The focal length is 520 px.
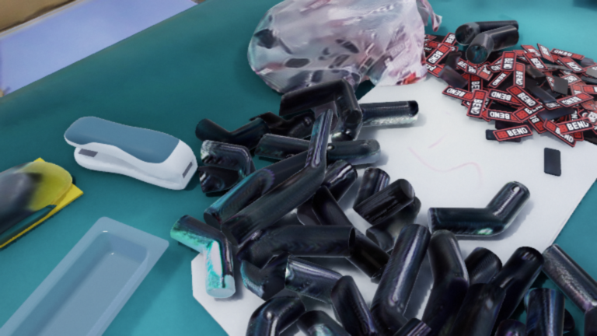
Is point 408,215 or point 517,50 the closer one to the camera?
point 408,215

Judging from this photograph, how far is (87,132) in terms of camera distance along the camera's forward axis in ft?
1.523

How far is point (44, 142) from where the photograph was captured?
0.520 meters

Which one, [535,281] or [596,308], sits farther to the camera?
[535,281]

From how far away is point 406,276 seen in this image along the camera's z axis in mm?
367

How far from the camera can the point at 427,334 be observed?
0.319 metres

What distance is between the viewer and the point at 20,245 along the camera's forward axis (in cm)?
43.3

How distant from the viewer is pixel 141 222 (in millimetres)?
446

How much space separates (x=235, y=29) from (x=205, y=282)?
375mm

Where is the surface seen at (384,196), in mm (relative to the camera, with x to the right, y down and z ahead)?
(66, 22, 400)

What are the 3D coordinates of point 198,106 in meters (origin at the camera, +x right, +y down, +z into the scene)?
(-0.105, -0.064, 0.552)

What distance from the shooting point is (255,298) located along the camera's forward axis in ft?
1.279

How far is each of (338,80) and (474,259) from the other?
206 millimetres

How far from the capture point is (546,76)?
549 millimetres

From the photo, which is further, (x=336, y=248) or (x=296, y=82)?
(x=296, y=82)

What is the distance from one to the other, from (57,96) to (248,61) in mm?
214

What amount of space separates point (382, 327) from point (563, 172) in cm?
24.0
